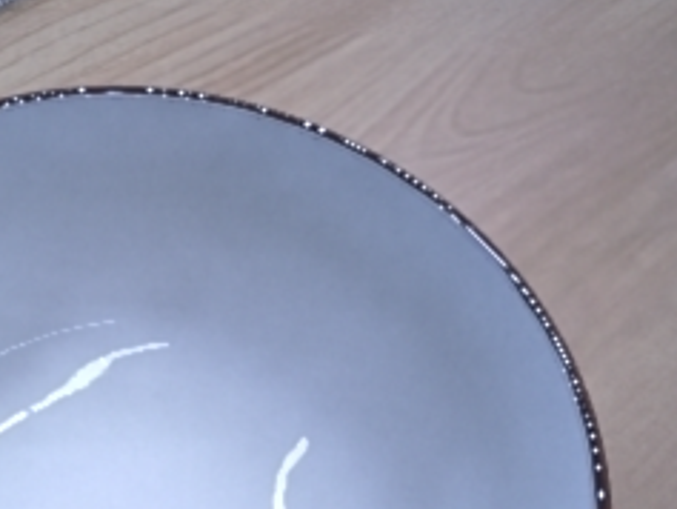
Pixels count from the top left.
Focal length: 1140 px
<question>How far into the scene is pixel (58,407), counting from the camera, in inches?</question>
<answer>It's about 7.5 in away.</answer>
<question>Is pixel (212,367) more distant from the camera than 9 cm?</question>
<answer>yes</answer>
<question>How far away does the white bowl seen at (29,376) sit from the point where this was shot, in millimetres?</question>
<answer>Approximately 191 mm.</answer>
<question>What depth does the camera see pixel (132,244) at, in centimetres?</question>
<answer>Pixel (132,244) sits about 19.1 cm away.</answer>
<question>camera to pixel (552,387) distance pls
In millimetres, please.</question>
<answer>158 mm.</answer>
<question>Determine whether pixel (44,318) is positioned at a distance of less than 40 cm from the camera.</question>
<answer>yes</answer>
